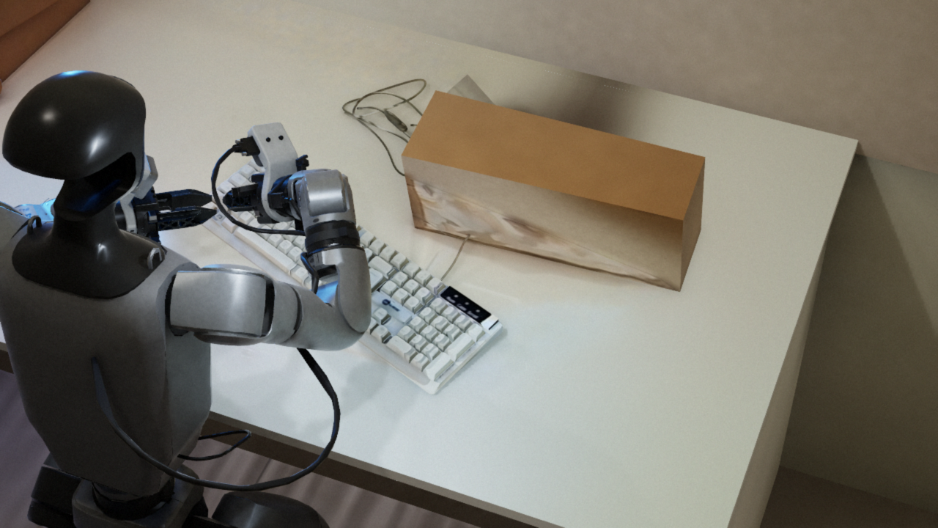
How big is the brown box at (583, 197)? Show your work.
Actual size ≈ 37.9 cm
Edge pixels: (402, 153), (701, 227)
Apparent size = sqrt((701 - 402)^2 + (227 - 153)^2) = 308 px
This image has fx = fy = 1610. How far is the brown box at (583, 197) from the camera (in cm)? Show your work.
Distance from the camera = focal length * actual size / apparent size = 1610 * 37.9 / 308 = 198.1 cm
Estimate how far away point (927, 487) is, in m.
2.677
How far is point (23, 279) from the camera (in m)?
1.634
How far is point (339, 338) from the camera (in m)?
1.766
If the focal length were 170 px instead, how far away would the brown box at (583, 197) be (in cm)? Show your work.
Distance from the camera = focal length * actual size / apparent size = 170 * 37.9 / 308 = 20.9 cm
